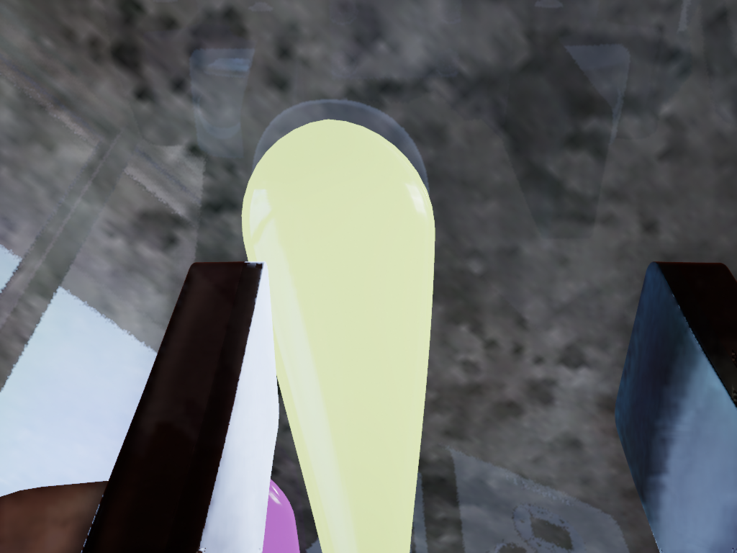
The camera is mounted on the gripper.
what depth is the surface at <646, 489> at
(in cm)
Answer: 7.6
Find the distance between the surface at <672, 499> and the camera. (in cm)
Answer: 6.9
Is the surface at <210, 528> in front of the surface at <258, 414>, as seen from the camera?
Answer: Yes
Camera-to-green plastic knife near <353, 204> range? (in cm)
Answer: 8.4
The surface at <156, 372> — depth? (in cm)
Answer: 6.2
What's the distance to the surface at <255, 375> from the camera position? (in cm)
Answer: 7.0
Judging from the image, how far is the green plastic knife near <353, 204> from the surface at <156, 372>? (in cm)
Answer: 3.1
